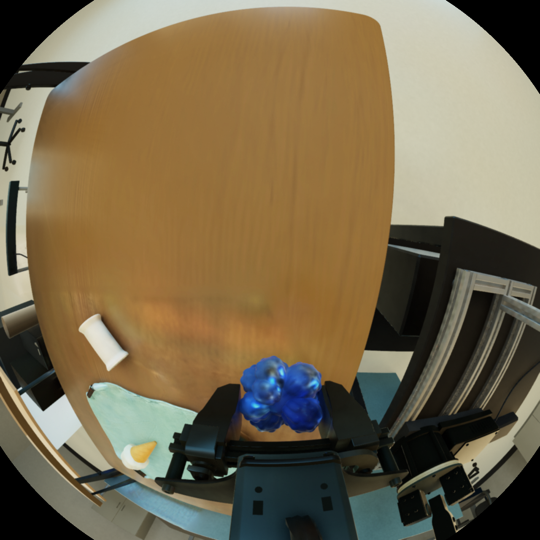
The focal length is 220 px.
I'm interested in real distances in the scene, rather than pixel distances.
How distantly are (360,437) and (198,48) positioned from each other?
0.909 feet

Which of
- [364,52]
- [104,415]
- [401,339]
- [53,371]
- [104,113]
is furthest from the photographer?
[53,371]

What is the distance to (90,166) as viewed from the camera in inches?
5.80

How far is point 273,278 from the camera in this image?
0.145 metres

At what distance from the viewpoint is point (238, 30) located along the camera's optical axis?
4.21 inches

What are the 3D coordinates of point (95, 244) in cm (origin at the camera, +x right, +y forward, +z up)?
(-16.3, 16.2, 2.3)

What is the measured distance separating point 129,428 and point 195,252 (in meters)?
0.288

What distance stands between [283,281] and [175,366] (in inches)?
4.95

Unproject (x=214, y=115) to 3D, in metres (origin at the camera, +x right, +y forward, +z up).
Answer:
(-0.039, 0.128, 0.109)

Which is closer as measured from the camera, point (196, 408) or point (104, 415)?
point (196, 408)

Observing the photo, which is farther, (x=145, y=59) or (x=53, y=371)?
(x=53, y=371)

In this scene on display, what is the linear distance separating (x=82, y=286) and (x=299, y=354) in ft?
0.734

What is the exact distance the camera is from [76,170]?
0.150 meters

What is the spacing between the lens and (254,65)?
0.378 feet

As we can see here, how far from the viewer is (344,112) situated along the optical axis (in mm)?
116

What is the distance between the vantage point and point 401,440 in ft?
0.691

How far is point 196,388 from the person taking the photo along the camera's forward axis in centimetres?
17.6
